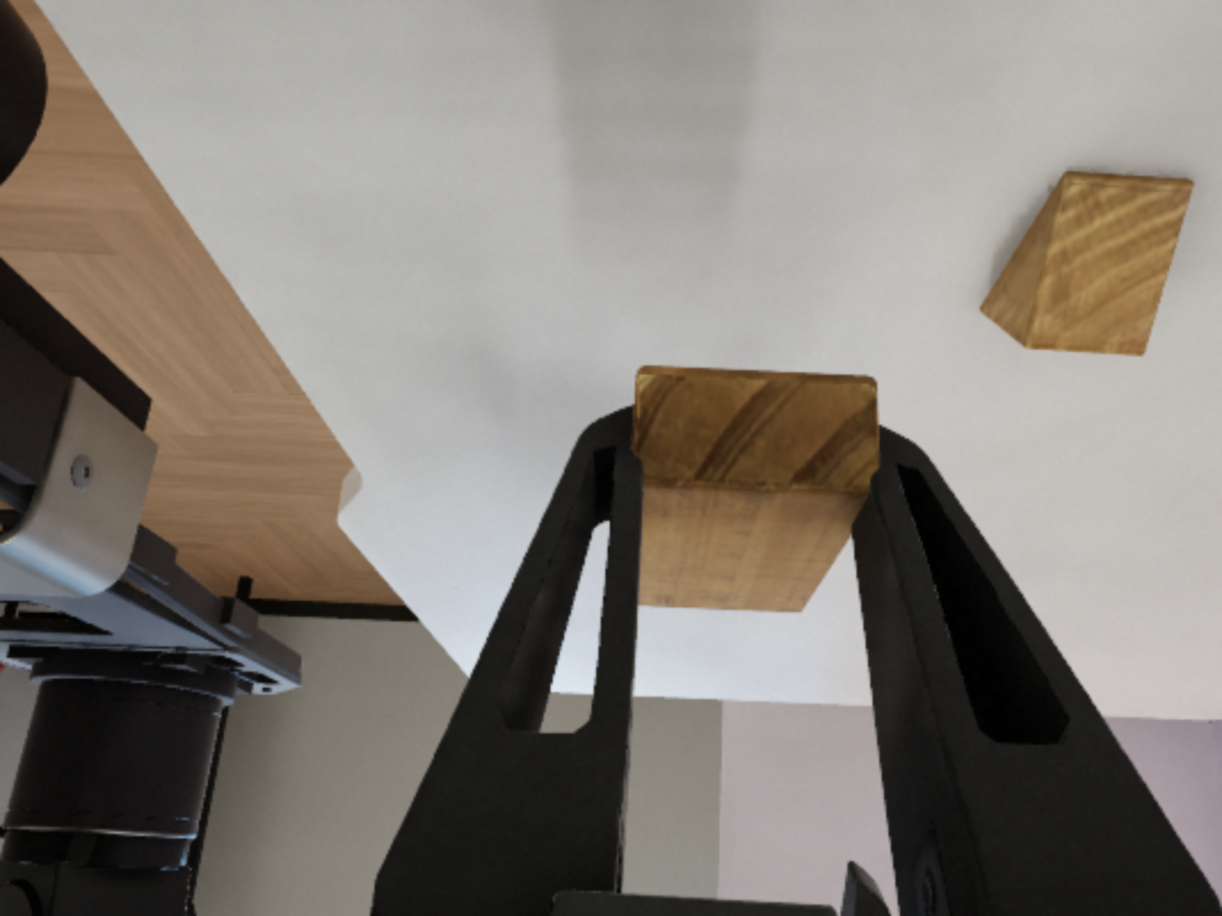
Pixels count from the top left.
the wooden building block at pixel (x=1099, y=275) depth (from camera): 18.8 cm
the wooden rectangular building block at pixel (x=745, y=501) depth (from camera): 11.7 cm
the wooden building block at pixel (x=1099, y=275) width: 2.8 cm
